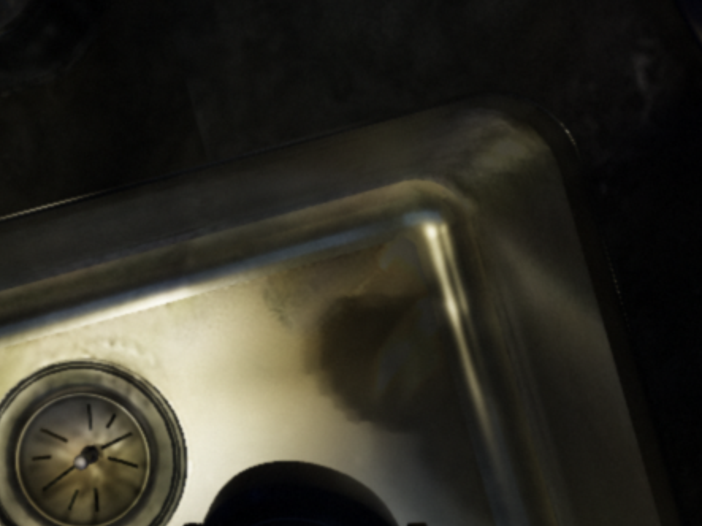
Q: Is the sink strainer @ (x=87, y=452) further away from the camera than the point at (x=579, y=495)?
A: Yes.
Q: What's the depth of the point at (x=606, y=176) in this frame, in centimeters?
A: Somewhere near 16.5 cm.
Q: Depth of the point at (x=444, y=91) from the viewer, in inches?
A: The depth is 6.4 in.
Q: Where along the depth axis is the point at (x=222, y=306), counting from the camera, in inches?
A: 11.8 in or so.
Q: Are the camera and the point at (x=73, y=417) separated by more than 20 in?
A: No.
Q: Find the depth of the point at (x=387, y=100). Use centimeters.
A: 16.1 cm, roughly.
